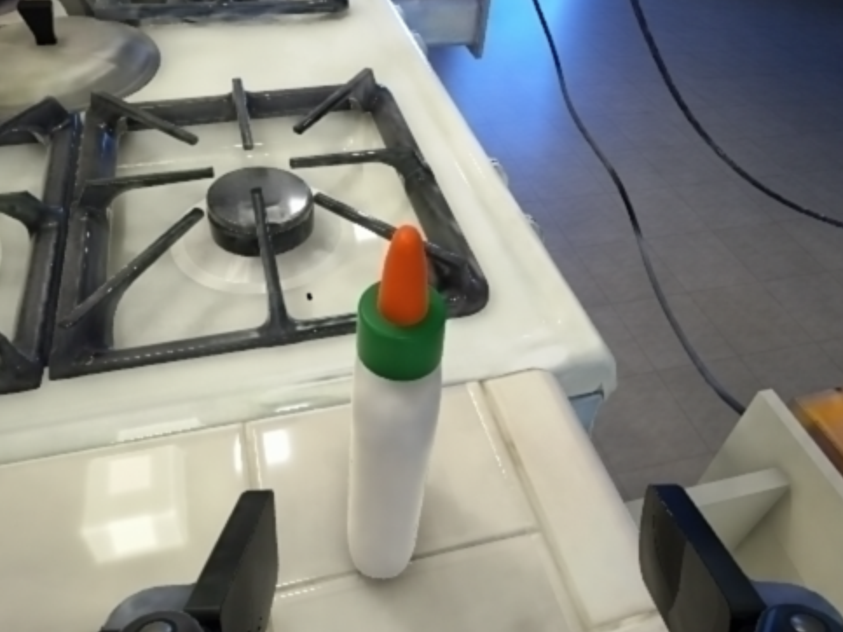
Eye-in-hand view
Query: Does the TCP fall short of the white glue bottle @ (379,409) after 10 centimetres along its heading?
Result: No.
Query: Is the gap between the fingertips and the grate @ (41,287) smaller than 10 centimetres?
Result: No.
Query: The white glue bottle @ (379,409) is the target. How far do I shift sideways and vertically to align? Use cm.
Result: Left 1.9 centimetres, then up 0.3 centimetres.
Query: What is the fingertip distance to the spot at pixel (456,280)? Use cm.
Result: 22.6 centimetres.
